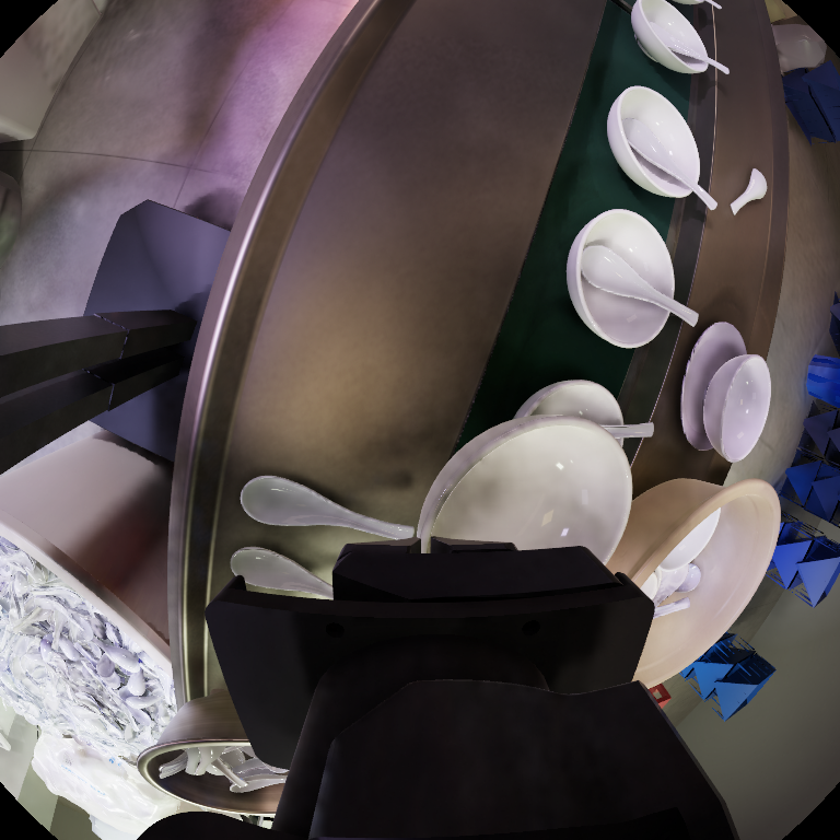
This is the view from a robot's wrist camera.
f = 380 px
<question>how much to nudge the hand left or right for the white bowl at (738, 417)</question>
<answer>Right by 37.0 centimeters</answer>
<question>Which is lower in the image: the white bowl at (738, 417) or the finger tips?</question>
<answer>The finger tips</answer>
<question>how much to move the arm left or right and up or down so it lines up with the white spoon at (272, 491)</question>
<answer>Left by 10.7 centimeters and up by 0.2 centimeters</answer>
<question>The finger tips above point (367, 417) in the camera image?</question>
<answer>No</answer>
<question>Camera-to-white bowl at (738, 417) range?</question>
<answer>33.8 centimeters</answer>
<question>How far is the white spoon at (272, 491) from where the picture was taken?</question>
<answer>25.4 centimeters</answer>
